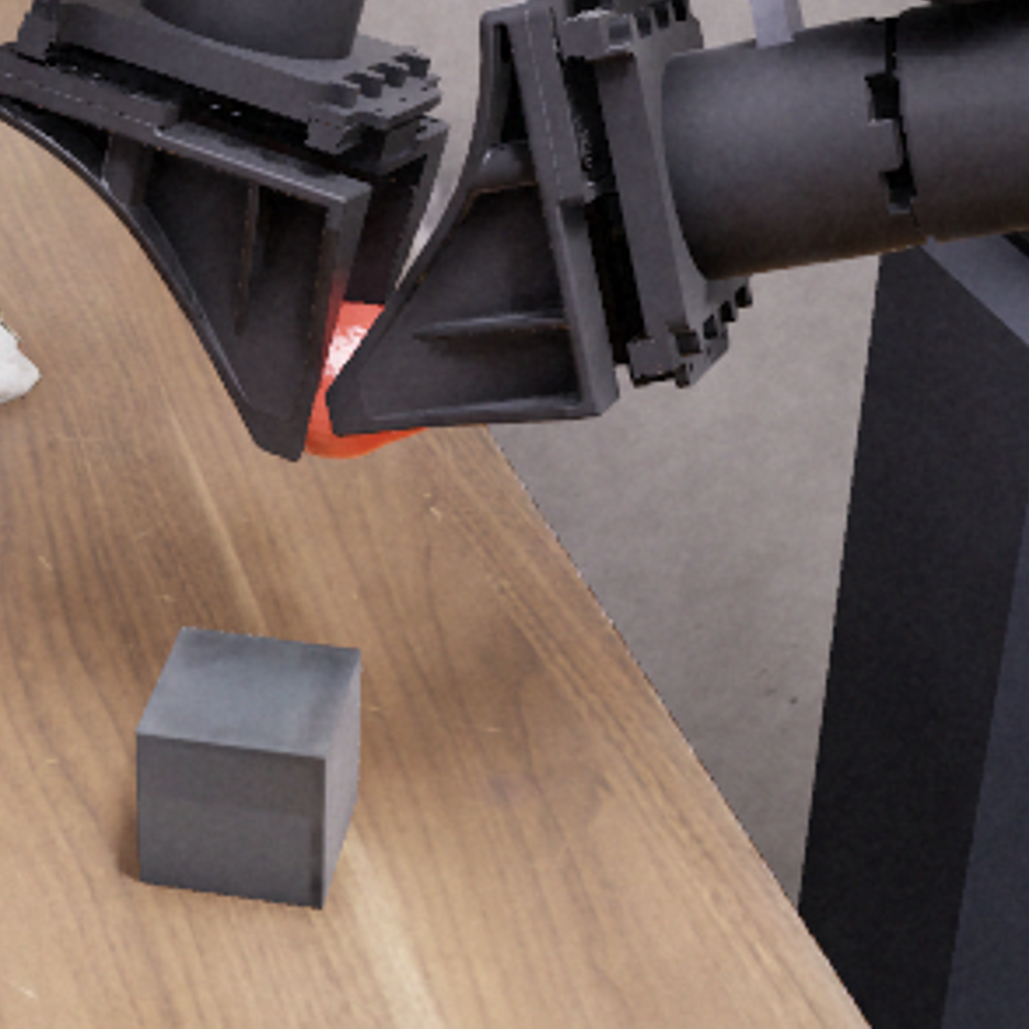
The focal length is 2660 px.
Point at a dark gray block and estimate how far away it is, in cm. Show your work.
Location: (218, 757)
Endpoints: (229, 895), (263, 637)
Span in the image = √((263 − 229)² + (895 − 637)²) = 260 px
Real span ≈ 7.3 cm
Depth = focal length × real span / span in the image = 2660 × 7.3 / 260 = 74.7 cm
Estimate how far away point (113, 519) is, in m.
0.913
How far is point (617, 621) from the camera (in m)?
1.750
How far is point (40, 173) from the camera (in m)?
1.167
